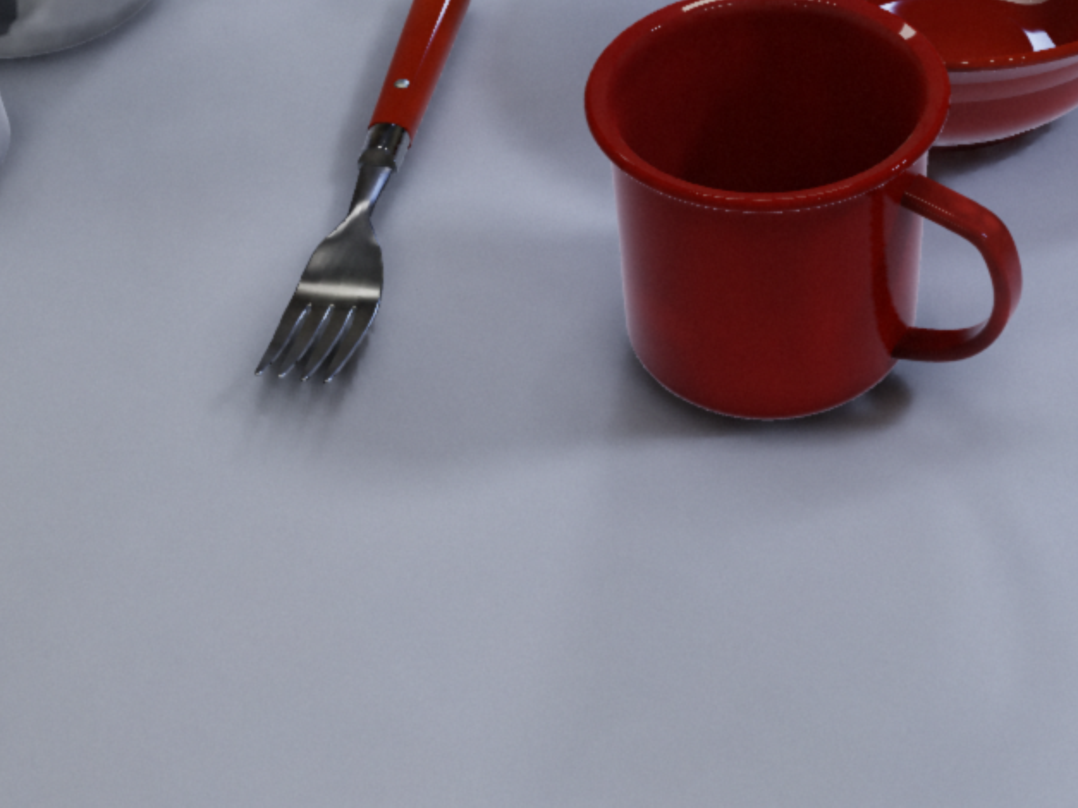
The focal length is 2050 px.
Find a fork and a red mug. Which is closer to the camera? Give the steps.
Fork: pixel (404, 90), depth ~ 63.5 cm
Red mug: pixel (810, 298), depth ~ 50.6 cm
Comparison: 50.6 < 63.5
Closer: red mug
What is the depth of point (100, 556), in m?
0.51
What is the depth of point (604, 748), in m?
0.46
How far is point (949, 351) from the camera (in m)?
0.53
